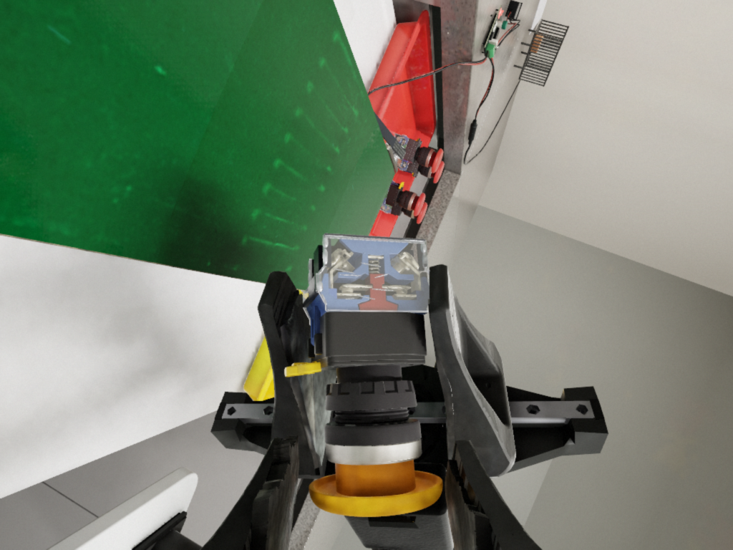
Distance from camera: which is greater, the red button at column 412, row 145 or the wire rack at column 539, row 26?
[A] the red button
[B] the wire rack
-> [B]
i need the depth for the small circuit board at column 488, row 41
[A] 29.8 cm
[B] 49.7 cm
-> [B]
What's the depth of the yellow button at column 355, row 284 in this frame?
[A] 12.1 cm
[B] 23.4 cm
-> [A]
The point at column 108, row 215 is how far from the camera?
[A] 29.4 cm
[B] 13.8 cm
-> [B]
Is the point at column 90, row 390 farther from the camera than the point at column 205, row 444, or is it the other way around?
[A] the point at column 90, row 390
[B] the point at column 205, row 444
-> [B]
